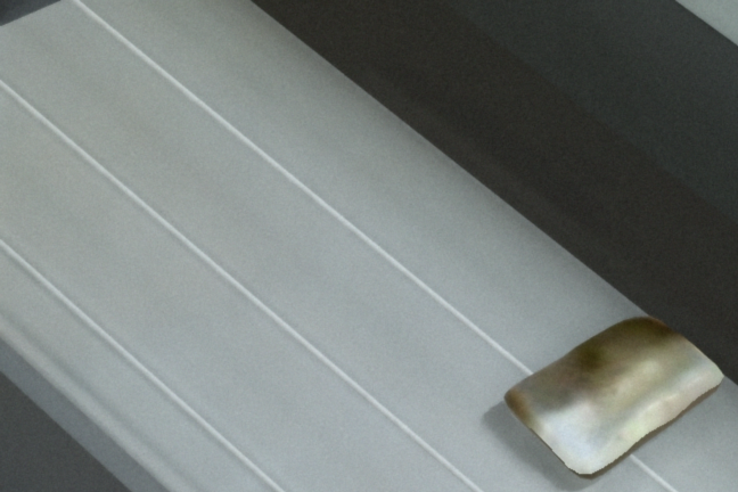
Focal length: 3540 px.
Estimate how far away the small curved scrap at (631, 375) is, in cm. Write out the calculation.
Actual span ≈ 3.0 cm
Edges: (541, 442), (684, 337)
Span in the image = √((684 − 541)² + (442 − 337)²) = 177 px
Distance = focal length × actual span / span in the image = 3540 × 3.0 / 177 = 60.0 cm
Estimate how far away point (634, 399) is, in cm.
57.0
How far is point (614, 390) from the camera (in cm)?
57.3
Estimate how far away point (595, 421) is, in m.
0.57
